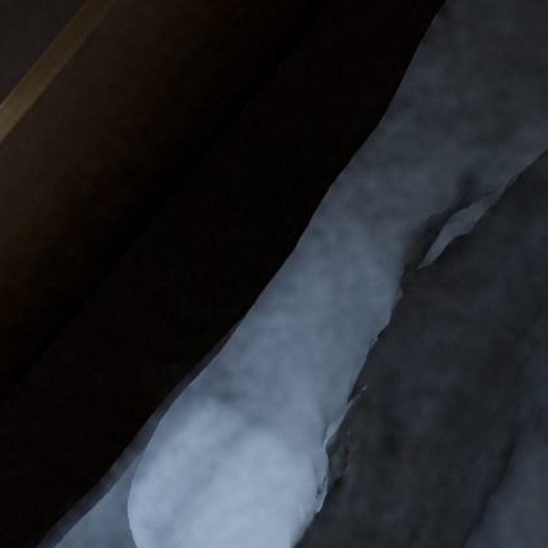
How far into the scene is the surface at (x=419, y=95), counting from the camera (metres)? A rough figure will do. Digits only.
2.3
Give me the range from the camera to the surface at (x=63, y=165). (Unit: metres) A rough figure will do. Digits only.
2.3
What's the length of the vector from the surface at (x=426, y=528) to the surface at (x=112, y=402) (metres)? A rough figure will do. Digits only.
0.4
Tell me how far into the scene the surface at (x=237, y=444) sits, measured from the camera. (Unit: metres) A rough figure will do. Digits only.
2.3
